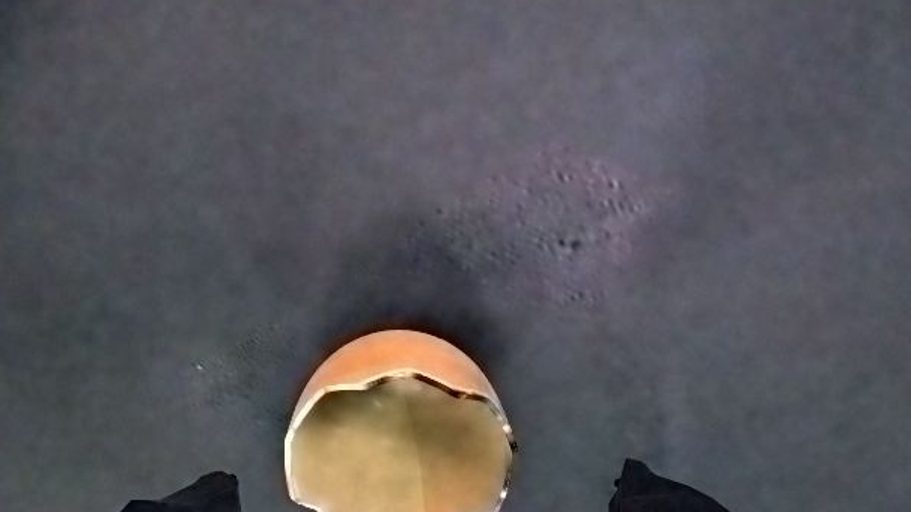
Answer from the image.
(1) Work out how far the gripper fingertips are from the eggshell cup. (in centimetres) Tell me briefly.
Solution: 3.7 cm in a straight line.
(2) Is the arm lined up on pixel (417,193), give or take 1.8 cm? Yes or no?
Solution: no
(3) Does the TCP fall short of pixel (417,193) after 8 cm along its heading? Yes or no?
Solution: no
